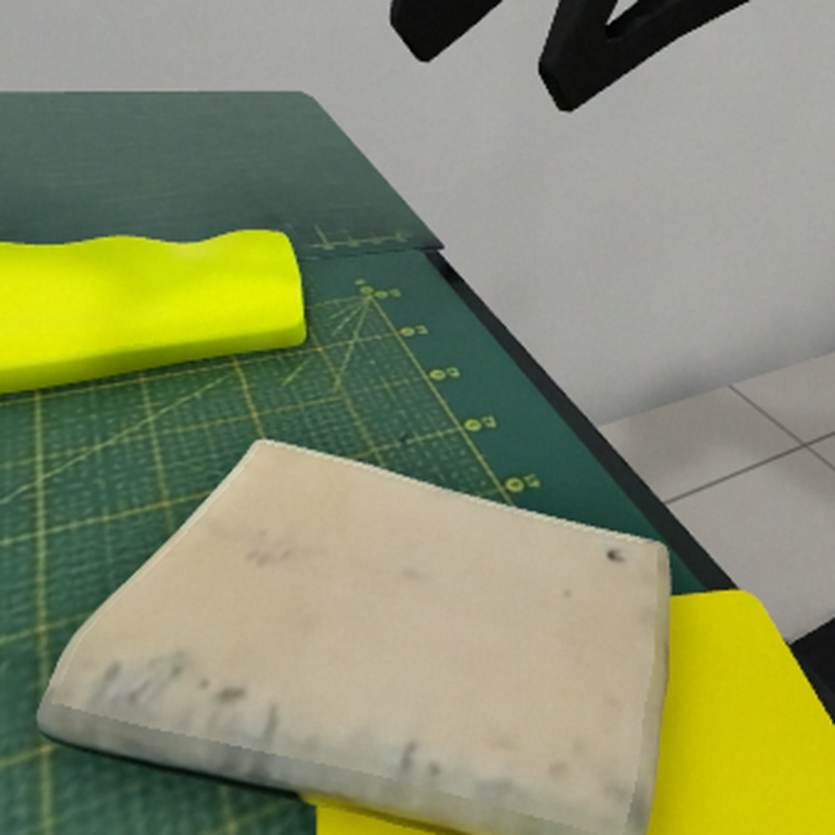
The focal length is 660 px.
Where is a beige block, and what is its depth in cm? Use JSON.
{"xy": [458, 660], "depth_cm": 11.8}
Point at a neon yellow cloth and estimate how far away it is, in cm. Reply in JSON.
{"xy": [35, 334], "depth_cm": 17.8}
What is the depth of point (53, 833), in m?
0.103
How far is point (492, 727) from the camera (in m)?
0.109
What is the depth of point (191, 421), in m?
0.176
